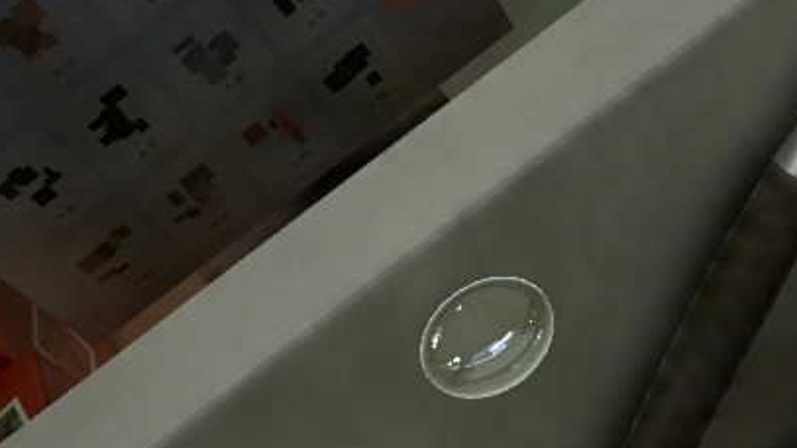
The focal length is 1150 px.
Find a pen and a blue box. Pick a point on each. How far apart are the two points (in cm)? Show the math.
Pen: pixel (729, 285), depth ≈ 16.8 cm
Blue box: pixel (140, 128), depth ≈ 37.2 cm
Offset across the image ≈ 15.3 cm
Depth offset = 37.2 − 16.8 = 20.4 cm
Total distance = √(offset across the image² + depth offset²) = √(15.3² + 20.4²) = 25.5 cm
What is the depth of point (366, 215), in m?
0.15
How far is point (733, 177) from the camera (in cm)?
16.6
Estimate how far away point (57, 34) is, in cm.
34.2
